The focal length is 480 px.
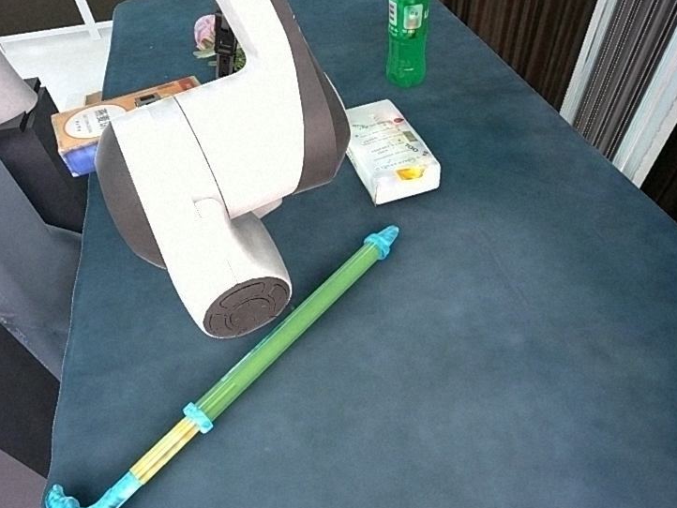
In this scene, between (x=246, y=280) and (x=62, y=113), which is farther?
(x=62, y=113)

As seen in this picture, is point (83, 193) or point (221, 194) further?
point (83, 193)

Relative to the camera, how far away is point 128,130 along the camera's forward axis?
307 mm

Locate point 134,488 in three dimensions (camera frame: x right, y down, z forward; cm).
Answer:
(-16.5, 19.0, 39.4)

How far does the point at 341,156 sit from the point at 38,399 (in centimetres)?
57.2

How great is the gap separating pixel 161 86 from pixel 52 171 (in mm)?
334

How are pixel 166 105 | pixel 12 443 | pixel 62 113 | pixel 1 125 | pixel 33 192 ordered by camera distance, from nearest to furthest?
pixel 166 105 → pixel 12 443 → pixel 62 113 → pixel 1 125 → pixel 33 192

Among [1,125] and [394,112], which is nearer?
[394,112]

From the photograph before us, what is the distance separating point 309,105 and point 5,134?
0.700 m

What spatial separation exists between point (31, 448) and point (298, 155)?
556 millimetres

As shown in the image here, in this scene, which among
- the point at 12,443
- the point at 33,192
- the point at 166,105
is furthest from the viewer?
the point at 33,192

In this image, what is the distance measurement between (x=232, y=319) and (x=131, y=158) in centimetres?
12.9

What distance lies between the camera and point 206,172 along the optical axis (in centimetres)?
31.4

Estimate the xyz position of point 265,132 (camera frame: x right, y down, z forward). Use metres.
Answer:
(-0.048, -0.081, 0.321)

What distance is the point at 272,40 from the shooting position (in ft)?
1.040

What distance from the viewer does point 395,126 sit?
66.4cm

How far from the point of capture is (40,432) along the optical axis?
64.5 cm

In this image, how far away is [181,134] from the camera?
1.012 feet

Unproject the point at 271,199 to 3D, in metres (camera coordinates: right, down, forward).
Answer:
(-0.050, -0.041, 0.358)

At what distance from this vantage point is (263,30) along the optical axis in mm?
314

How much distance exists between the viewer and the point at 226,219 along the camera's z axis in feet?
1.092

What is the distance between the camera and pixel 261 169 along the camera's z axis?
0.328 m

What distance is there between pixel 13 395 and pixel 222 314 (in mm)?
432
